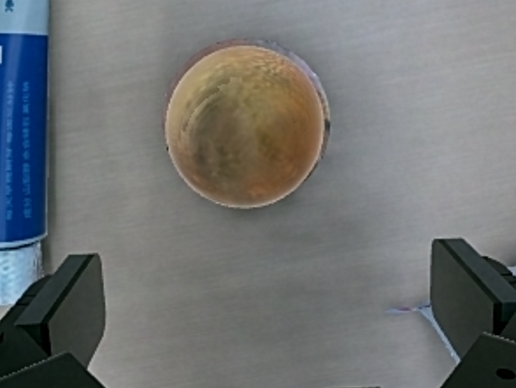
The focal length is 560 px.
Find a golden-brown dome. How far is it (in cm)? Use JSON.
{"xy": [234, 109], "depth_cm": 22.0}
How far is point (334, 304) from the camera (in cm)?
29.6
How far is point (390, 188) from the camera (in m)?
0.284
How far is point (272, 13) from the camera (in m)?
0.269
